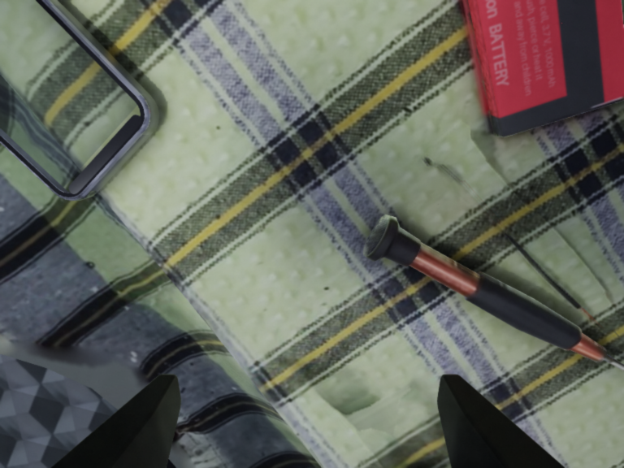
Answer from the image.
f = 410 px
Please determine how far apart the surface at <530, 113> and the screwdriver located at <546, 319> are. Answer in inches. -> 3.1 inches
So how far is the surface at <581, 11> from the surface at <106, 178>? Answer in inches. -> 6.8 inches
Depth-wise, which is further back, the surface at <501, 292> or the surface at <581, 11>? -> The surface at <501, 292>
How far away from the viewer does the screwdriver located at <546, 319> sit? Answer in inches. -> 6.3 inches
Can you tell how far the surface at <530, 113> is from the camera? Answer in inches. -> 5.6 inches
